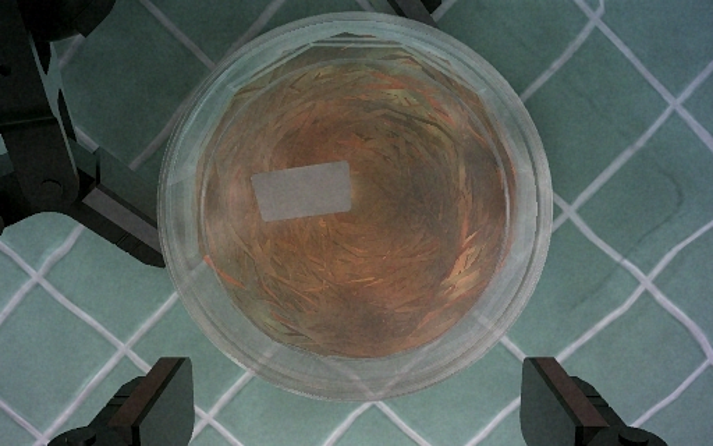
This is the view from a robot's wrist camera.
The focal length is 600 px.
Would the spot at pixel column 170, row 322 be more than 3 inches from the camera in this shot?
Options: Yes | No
Yes
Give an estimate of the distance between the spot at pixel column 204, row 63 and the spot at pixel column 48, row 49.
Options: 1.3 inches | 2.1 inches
2.1 inches
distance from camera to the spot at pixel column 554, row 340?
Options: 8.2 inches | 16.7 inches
8.2 inches
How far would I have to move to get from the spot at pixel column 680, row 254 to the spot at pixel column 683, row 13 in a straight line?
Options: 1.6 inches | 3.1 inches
3.1 inches
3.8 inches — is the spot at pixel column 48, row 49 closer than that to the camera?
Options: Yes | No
No
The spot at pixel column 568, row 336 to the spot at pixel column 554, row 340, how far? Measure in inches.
0.2 inches
